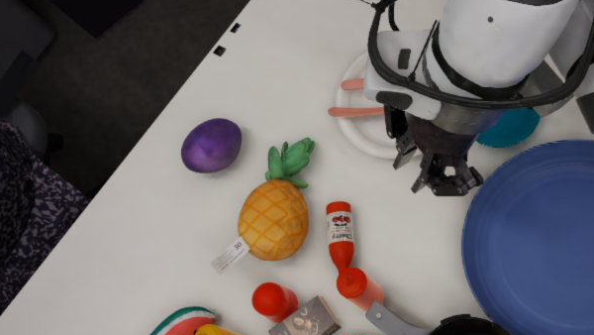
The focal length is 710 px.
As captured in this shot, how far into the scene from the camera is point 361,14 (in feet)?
3.299

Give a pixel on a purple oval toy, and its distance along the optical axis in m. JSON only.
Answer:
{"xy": [217, 143], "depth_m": 0.940}

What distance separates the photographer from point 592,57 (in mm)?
515

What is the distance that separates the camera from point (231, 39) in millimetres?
1067

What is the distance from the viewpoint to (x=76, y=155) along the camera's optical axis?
208.7cm

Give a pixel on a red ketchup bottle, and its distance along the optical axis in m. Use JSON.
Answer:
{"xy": [357, 294], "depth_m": 0.769}

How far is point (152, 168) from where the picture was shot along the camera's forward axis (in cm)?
102.9

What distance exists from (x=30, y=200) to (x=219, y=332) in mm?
648

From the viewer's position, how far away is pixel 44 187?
1.321 metres

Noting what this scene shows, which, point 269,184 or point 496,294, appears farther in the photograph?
point 269,184

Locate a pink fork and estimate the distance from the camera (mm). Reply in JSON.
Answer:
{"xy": [378, 110], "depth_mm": 917}

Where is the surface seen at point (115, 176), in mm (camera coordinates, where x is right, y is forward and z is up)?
(-265, 1046, -14)

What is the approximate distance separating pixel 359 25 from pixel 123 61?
1.314 m

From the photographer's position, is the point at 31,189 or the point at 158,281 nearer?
the point at 158,281

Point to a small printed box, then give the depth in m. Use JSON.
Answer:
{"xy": [292, 329], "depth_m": 0.852}

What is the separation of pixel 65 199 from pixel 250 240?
60.8cm

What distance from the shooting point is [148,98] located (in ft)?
6.808

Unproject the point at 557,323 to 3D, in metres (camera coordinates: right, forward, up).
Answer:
(0.286, 0.764, -0.171)

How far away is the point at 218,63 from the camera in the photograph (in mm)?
1058

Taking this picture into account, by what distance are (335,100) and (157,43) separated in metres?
1.290

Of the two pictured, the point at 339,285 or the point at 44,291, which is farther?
the point at 44,291

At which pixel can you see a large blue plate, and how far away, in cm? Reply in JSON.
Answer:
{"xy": [546, 272], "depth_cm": 78.6}

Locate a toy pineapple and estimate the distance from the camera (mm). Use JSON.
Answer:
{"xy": [267, 210], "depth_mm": 854}
